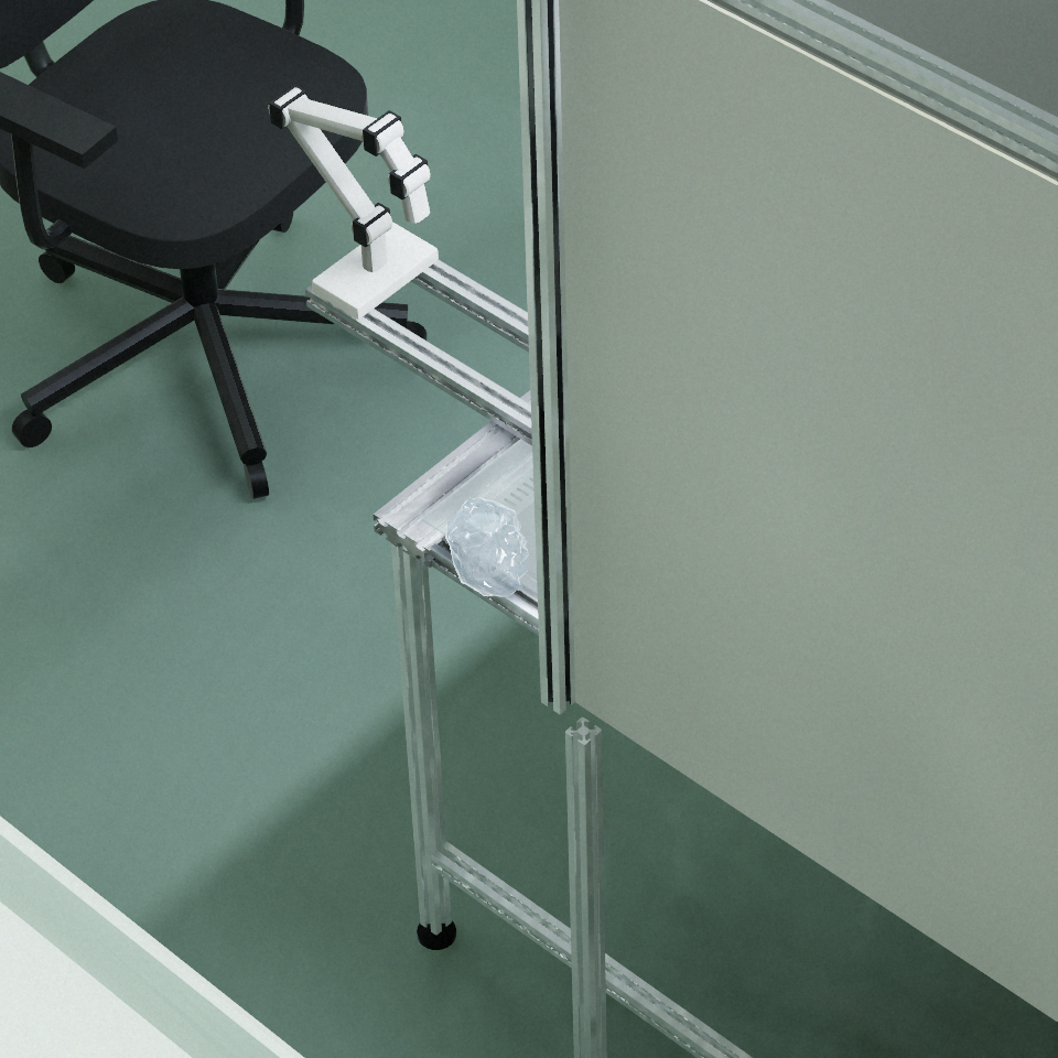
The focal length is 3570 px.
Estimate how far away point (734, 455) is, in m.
3.541
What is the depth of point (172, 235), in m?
4.968
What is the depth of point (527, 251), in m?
3.551
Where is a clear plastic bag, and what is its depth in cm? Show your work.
Pixel: (482, 526)
Edge pixels: (452, 557), (523, 536)
Span in pixels = sqrt((523 - 452)^2 + (557 - 536)^2) = 74 px
Physical span: about 8.5 cm
Depth = focal length * physical span / span in pixels = 3570 * 8.5 / 74 = 410.1 cm
